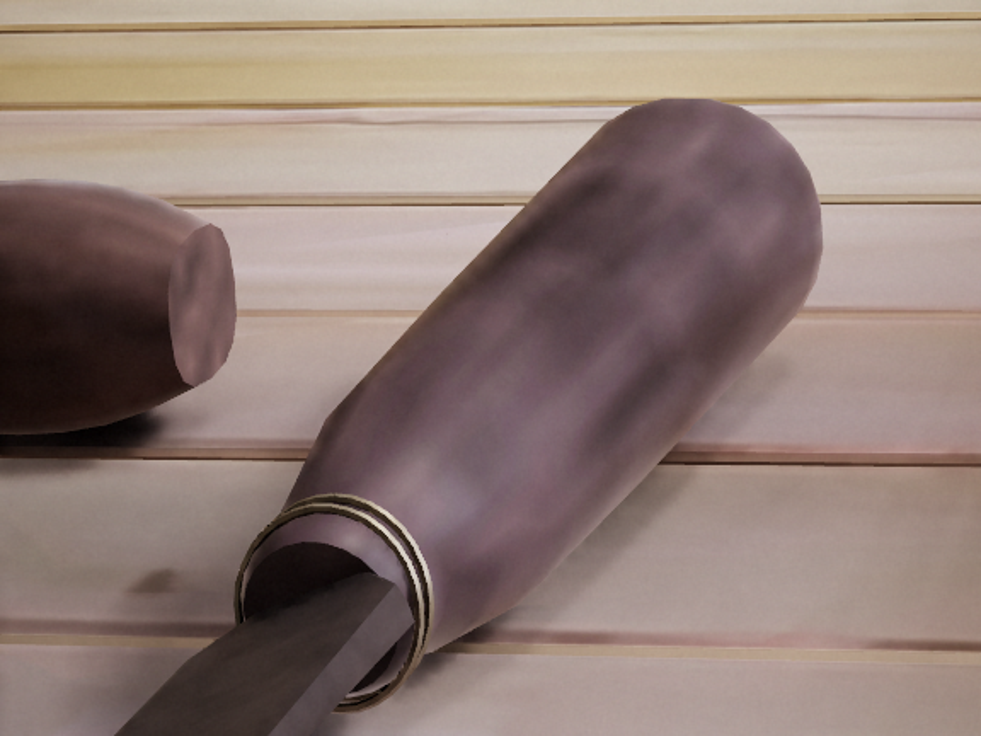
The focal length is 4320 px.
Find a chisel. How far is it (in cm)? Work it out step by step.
Location: (433, 428)
Opposite edges: (374, 366), (572, 550)
Size in the image = sqrt((572 - 374)^2 + (550 - 366)^2) = 270 px
Actual size ≈ 3.8 cm
Depth = focal length * actual size / size in the image = 4320 * 3.8 / 270 = 60.8 cm
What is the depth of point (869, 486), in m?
0.656
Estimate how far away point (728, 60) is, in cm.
94.5
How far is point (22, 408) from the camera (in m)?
0.693
